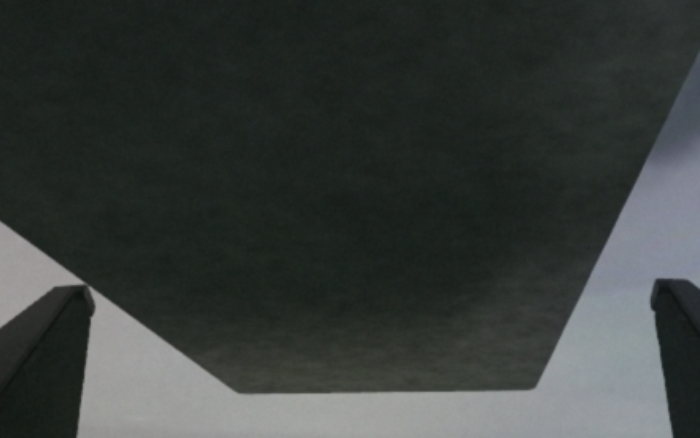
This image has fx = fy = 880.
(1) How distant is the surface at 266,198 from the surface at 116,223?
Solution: That's roughly 17 mm.
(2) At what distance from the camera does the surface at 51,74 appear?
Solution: It's roughly 67 mm from the lens.
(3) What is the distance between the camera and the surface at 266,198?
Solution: 85 mm from the camera.
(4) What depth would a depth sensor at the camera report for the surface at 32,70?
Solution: I'd estimate 67 mm.
